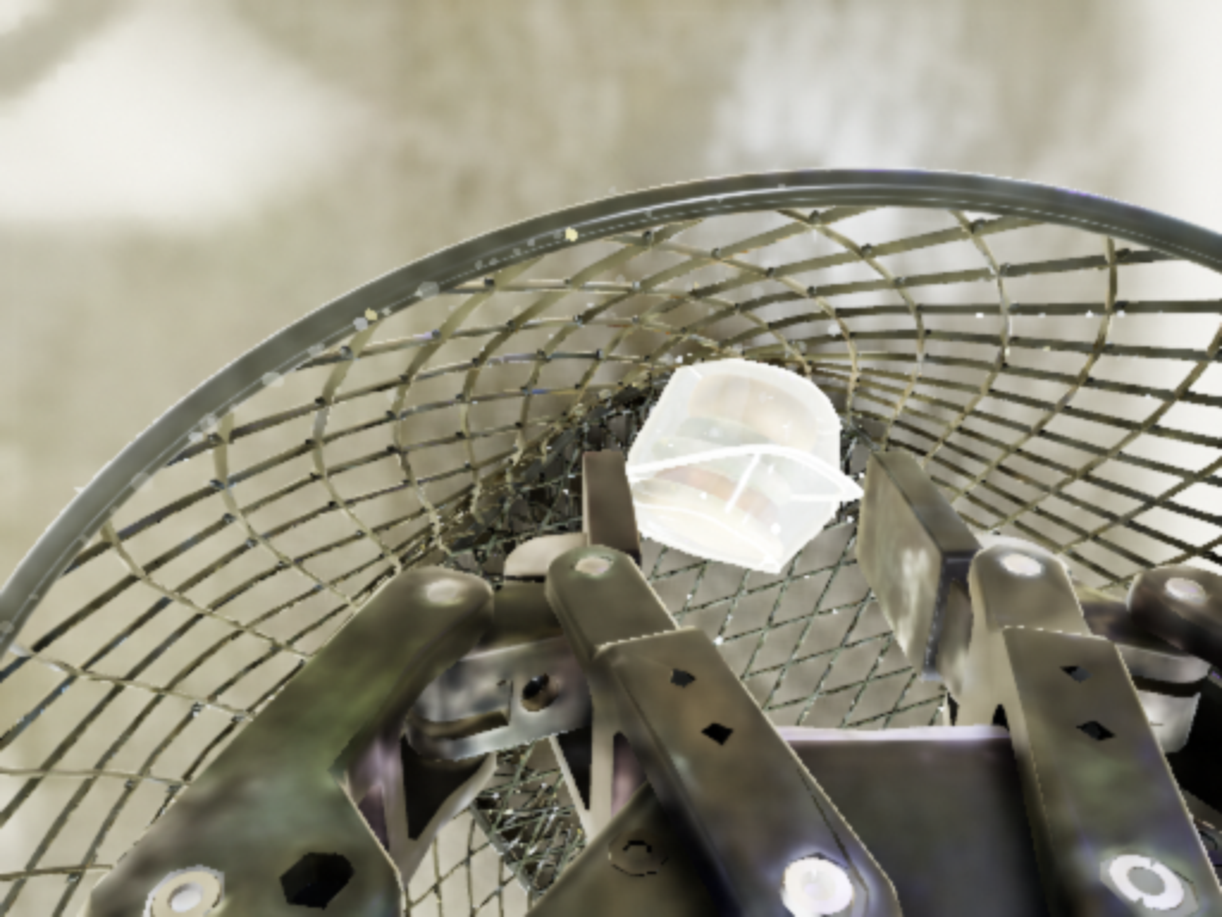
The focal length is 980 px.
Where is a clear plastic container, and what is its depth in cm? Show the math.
Position in the image: (731, 423)
Opposite edges: (637, 434), (861, 487)
Size in the image = sqrt((861 - 637)^2 + (487 - 434)^2) = 230 px
Real size: about 3.9 cm
Depth = focal length * real size / size in the image = 980 * 3.9 / 230 = 16.6 cm
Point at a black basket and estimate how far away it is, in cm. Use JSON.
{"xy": [850, 201], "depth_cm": 7.6}
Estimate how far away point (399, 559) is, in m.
0.157
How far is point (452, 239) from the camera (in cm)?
18.2
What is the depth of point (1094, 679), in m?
0.099
